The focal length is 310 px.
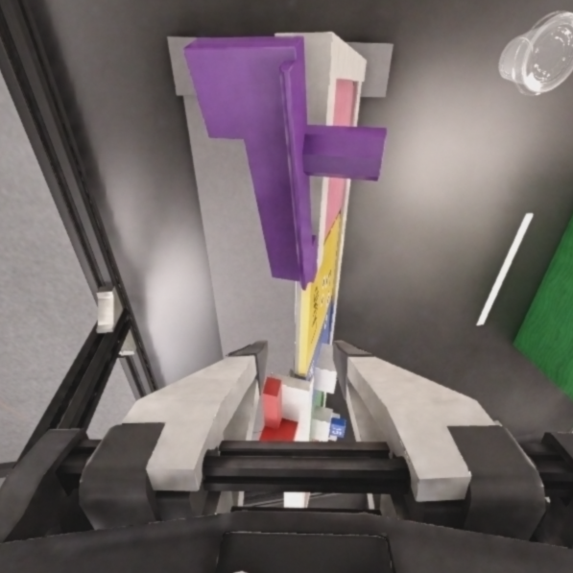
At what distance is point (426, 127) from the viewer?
0.259m

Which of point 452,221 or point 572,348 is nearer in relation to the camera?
point 452,221

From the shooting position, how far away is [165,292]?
0.306m

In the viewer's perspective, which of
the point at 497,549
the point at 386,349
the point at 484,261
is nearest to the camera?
the point at 497,549

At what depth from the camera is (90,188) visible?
0.792 feet

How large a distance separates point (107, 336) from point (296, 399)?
162 millimetres

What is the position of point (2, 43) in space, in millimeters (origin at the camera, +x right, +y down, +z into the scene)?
(-159, -136, 180)

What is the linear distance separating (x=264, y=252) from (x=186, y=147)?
10.2 centimetres

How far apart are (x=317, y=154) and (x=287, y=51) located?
0.025m

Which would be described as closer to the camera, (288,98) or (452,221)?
(288,98)

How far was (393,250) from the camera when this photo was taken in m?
0.318

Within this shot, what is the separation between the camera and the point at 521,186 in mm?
301

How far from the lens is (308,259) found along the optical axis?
0.404ft

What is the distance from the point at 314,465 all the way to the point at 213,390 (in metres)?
0.037

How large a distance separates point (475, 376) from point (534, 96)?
362 mm

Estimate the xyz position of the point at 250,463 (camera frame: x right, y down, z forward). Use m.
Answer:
(-0.009, 0.045, 0.079)

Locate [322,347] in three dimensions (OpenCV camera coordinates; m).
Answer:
(0.031, 0.053, 0.266)

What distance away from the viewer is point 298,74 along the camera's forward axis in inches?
2.92

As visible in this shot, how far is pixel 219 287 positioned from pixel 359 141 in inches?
8.84

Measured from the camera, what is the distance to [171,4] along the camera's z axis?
0.650 ft

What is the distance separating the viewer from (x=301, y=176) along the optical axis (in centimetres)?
9.2

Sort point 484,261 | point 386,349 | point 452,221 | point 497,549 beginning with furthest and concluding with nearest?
point 386,349 > point 484,261 > point 452,221 > point 497,549

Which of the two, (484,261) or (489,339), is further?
(489,339)
